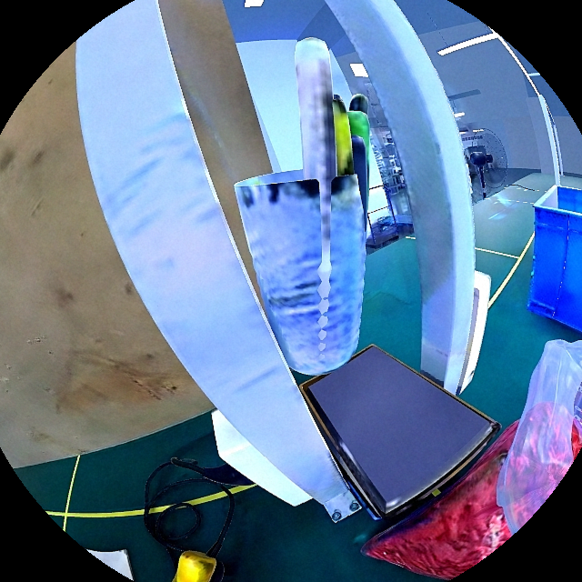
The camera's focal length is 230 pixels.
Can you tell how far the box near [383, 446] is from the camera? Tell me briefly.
Looks like 14.5 cm.

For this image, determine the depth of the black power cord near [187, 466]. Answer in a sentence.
It's roughly 15.4 cm from the lens.

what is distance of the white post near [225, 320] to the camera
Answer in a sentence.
The white post near [225, 320] sits about 9.0 cm away.

